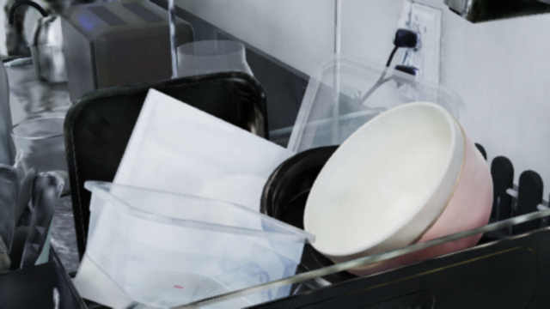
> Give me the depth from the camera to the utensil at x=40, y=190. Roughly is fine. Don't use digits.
fifty-eight centimetres
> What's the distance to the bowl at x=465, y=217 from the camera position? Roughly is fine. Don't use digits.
sixty-five centimetres
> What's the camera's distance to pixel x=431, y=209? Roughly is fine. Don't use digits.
sixty-three centimetres
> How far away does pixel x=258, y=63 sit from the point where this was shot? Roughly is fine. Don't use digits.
one hundred forty-seven centimetres
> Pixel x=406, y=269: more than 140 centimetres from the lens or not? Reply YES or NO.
NO
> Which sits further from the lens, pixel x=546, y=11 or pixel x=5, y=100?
pixel x=5, y=100
